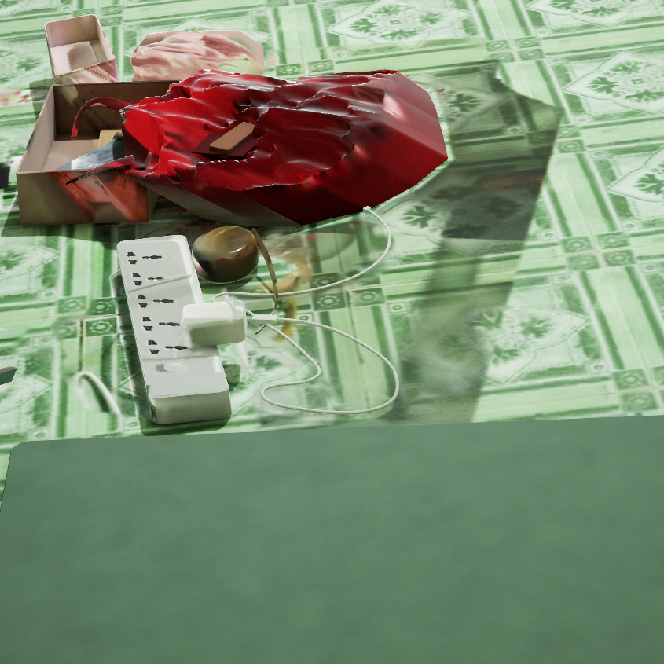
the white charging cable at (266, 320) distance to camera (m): 2.32
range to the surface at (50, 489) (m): 2.17
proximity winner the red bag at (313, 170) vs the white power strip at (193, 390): white power strip
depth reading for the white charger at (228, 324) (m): 2.31
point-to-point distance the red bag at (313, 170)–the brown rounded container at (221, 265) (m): 0.21
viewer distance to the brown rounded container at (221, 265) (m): 2.51
